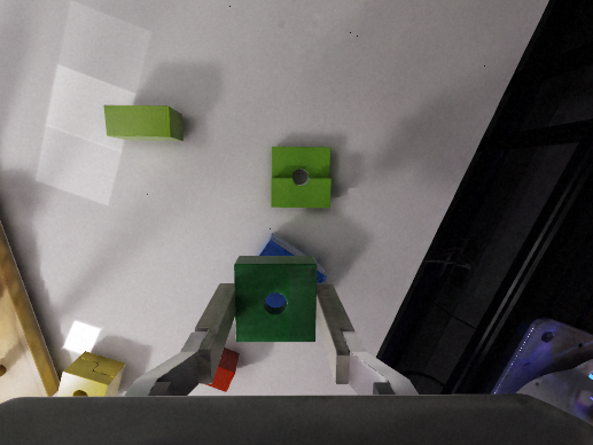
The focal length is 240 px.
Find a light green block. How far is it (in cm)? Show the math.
Position in the image: (282, 193)
Endpoints: (301, 146), (301, 207)
Apparent size = 207 - 146 = 61 px
Actual size ~ 6.1 cm
Depth = focal length * actual size / apparent size = 240 * 6.1 / 61 = 24.0 cm
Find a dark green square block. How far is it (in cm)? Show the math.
Position in the image: (302, 315)
Endpoints: (275, 256), (275, 341)
Apparent size = 341 - 256 = 85 px
Actual size ~ 6.2 cm
Depth = focal length * actual size / apparent size = 240 * 6.2 / 85 = 17.5 cm
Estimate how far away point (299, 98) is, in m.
0.24
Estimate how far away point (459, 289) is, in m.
1.08
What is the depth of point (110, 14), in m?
0.23
